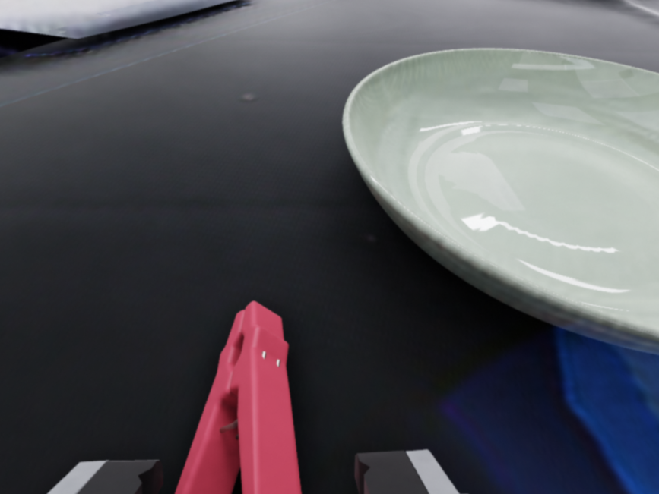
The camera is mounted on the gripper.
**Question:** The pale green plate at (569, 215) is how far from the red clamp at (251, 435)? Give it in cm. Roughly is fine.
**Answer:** About 16cm

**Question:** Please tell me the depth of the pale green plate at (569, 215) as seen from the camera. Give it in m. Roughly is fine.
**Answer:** About 0.17m

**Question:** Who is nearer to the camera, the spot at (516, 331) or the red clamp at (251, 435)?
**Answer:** The red clamp at (251, 435)

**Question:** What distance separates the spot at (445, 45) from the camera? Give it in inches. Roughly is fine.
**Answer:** About 13in

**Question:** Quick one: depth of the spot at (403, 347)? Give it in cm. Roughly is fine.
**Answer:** About 12cm

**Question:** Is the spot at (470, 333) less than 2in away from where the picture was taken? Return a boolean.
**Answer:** False

